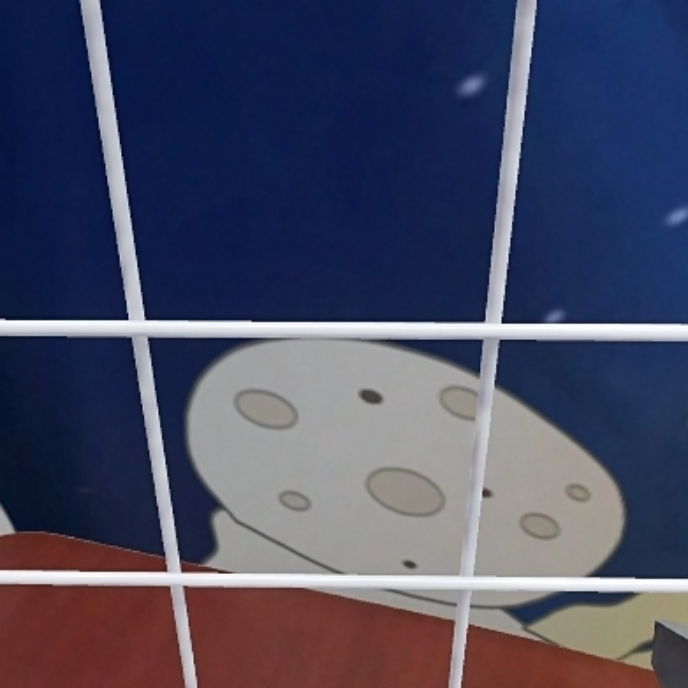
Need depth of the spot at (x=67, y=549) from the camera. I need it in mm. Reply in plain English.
The depth of the spot at (x=67, y=549) is 394 mm.

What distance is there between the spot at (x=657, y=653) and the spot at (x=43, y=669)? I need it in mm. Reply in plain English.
Between the spot at (x=657, y=653) and the spot at (x=43, y=669), the distance is 308 mm.

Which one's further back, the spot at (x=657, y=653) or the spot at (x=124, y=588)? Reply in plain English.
For the spot at (x=657, y=653) versus the spot at (x=124, y=588), the deeper object is the spot at (x=124, y=588).

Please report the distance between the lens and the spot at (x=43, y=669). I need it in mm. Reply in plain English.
The estimated depth of the spot at (x=43, y=669) from the camera is 342 mm.

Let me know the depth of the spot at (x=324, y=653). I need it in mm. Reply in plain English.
The distance from the camera to the spot at (x=324, y=653) is 348 mm.

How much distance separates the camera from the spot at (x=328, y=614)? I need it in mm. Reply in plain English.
The distance from the camera to the spot at (x=328, y=614) is 364 mm.

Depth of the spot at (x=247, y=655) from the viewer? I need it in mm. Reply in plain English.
The z-distance from the camera to the spot at (x=247, y=655) is 347 mm.

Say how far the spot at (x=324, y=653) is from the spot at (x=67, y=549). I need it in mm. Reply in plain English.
Measured in 3D, the distance from the spot at (x=324, y=653) to the spot at (x=67, y=549) is 123 mm.

